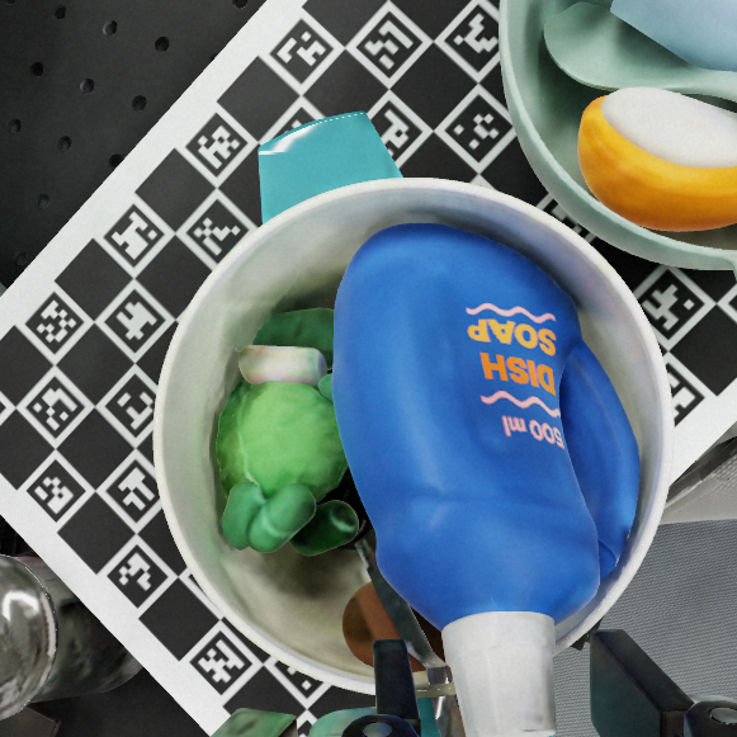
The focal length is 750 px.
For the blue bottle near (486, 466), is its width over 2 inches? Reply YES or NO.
YES.
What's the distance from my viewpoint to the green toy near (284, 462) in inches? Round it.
Approximately 8 inches.
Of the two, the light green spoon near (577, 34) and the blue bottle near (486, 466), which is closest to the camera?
The blue bottle.
